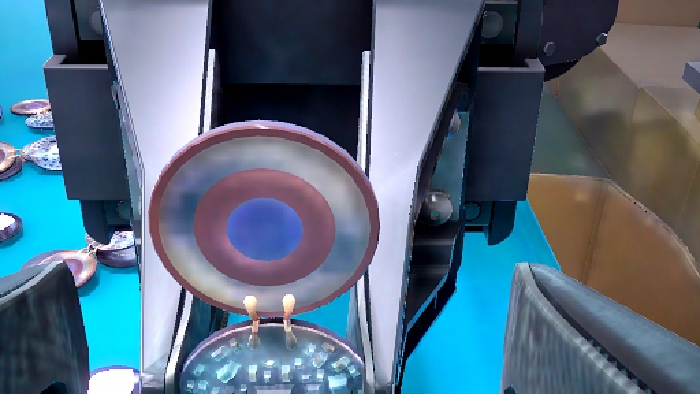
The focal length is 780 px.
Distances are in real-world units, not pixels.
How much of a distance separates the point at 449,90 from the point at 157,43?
49 millimetres

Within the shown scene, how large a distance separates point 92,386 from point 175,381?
15.8cm

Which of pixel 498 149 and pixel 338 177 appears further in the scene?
pixel 498 149

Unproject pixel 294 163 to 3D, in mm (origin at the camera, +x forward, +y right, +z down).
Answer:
(80, -6, -3)

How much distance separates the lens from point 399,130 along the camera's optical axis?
0.392ft

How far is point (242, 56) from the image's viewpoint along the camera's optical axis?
5.98 inches

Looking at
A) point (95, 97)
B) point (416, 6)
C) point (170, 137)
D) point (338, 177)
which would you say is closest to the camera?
point (338, 177)

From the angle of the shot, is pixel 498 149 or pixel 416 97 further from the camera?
pixel 498 149

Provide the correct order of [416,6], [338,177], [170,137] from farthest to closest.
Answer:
1. [416,6]
2. [170,137]
3. [338,177]

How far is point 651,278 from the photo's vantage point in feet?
3.21

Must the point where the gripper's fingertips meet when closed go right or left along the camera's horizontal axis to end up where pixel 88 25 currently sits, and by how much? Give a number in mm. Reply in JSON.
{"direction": "left", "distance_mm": 48}

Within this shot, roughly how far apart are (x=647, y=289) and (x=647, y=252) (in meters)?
0.05

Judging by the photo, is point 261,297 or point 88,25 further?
point 88,25

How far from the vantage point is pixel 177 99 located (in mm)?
123

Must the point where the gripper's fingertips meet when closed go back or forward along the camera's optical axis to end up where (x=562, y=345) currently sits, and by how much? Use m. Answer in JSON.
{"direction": "back", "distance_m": 0.023}

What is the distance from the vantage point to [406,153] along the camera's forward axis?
0.382 ft

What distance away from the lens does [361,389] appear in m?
0.10

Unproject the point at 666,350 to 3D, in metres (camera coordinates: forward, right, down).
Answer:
(0.051, 0.020, 0.010)

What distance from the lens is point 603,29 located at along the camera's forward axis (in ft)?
0.84

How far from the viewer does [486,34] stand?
0.16 meters

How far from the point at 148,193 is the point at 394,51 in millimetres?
48

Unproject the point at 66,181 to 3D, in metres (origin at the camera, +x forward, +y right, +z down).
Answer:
(0.170, -0.062, -0.003)

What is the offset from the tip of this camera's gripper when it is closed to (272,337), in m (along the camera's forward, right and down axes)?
(0.015, -0.003, 0.004)

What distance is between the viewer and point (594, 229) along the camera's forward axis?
110.9 centimetres

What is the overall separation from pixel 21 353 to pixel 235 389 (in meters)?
0.04

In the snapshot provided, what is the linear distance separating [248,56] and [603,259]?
1.01m

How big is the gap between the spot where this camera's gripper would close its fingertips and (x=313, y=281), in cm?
1.1
